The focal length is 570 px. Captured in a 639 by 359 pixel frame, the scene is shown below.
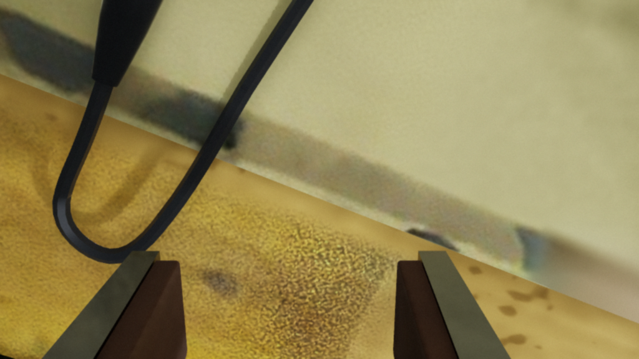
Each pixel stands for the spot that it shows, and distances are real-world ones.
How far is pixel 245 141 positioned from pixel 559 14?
0.231 feet

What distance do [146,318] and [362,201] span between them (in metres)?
0.07

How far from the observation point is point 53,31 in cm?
11.3

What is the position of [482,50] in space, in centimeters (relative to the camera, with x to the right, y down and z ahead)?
(3.4, -2.7, 11.8)

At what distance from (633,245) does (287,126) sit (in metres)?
0.09

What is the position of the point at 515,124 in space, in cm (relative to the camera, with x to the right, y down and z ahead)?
(4.3, -1.2, 12.3)

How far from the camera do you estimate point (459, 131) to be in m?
0.12

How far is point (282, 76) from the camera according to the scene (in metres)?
0.12

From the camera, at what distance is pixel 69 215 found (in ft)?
0.40

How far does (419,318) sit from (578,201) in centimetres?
8.4

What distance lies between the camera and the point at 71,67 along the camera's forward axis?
0.378ft

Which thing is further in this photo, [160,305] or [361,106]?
[361,106]

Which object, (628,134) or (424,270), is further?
(628,134)

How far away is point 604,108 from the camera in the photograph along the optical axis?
123 mm

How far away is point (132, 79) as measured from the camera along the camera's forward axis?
0.12 metres

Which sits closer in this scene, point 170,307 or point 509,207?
point 170,307

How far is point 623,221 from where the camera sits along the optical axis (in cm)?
13.2
